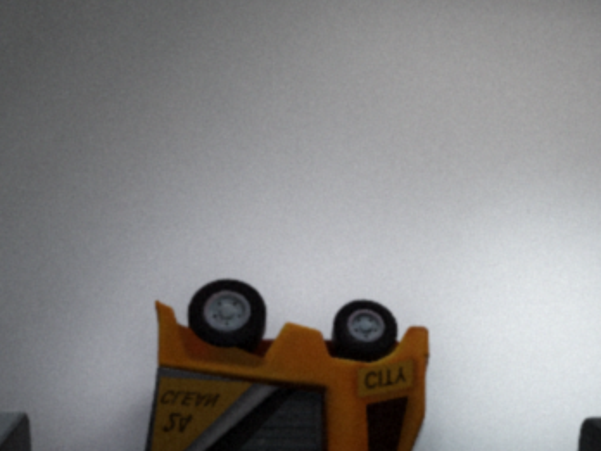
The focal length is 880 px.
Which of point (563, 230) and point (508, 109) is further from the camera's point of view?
point (508, 109)

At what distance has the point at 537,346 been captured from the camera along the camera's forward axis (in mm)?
170

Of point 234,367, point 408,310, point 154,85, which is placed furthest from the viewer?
point 154,85

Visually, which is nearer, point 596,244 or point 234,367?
point 234,367

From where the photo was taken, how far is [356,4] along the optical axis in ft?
0.767

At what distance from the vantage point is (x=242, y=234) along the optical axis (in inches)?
7.19

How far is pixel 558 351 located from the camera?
0.170 metres

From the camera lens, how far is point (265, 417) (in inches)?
5.03

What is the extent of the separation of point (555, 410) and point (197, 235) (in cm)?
7.6

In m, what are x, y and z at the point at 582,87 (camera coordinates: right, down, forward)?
(0.068, -0.034, 0.217)

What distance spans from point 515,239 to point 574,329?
0.075ft

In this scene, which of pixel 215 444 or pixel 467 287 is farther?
pixel 467 287

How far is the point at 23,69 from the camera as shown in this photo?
21.1 cm

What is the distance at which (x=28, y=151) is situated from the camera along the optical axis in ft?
0.636

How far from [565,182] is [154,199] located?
0.295 feet

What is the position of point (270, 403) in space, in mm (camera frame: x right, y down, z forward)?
(-5, 26, 129)

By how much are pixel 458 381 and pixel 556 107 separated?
0.080 m

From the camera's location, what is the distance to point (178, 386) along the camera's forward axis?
128 mm

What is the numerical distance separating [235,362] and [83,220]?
6.6 cm

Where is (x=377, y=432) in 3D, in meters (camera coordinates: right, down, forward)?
(0.011, 0.029, 0.126)

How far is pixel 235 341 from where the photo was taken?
13.3cm

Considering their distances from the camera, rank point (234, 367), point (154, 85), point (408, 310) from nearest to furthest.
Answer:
1. point (234, 367)
2. point (408, 310)
3. point (154, 85)

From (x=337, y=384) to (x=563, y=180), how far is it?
0.300 ft
